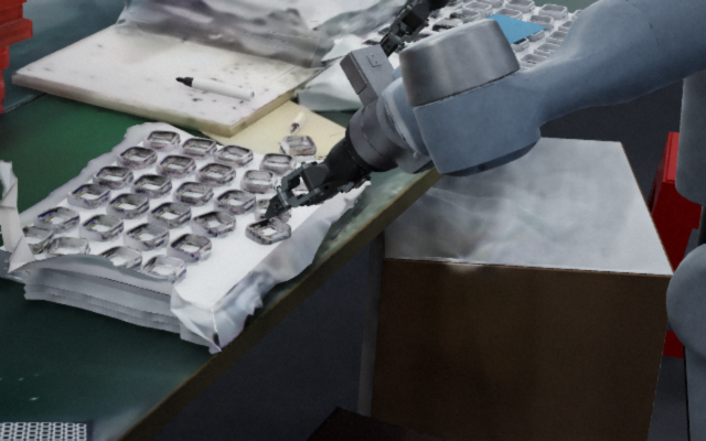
How far would I have to move to get from pixel 341,357 to the white board at 118,53 in a straight line? Round it.
about 0.9 meters
In this picture, how far from the camera is pixel 341,357? Round it.
about 3.1 meters
Less than 4 meters from the camera: is that where the white board at 118,53 is? Write 1 for yes and 0 for no.
1
Check the photo: how much farther is pixel 667,433 than pixel 693,12? Round it.
about 1.7 meters
Measured from the camera, is pixel 548,114 farther than pixel 140,38? Write 1 for yes and 0 for no.
0
